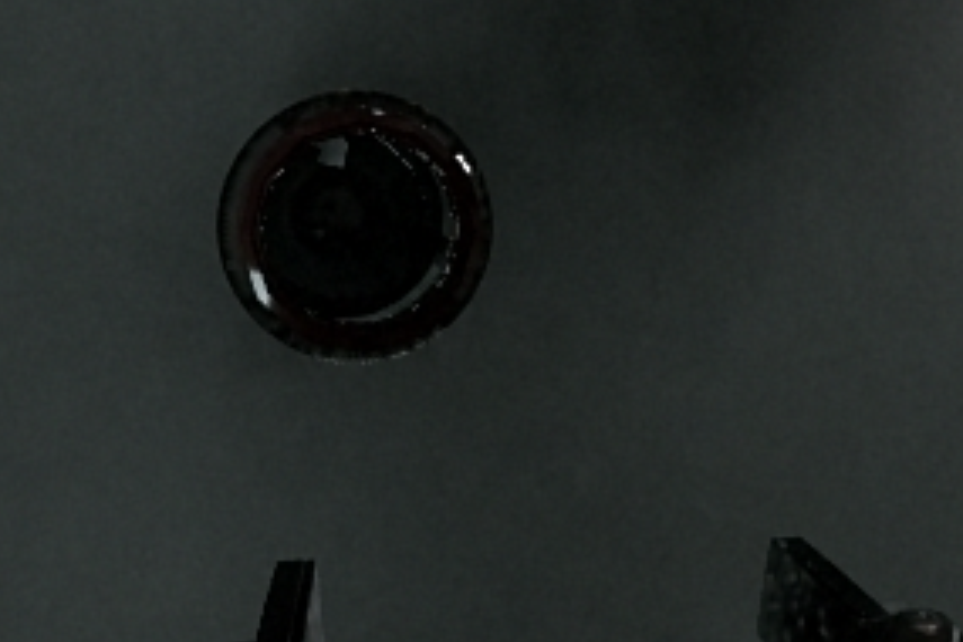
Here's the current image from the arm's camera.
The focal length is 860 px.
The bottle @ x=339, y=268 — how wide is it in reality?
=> 6.2 cm
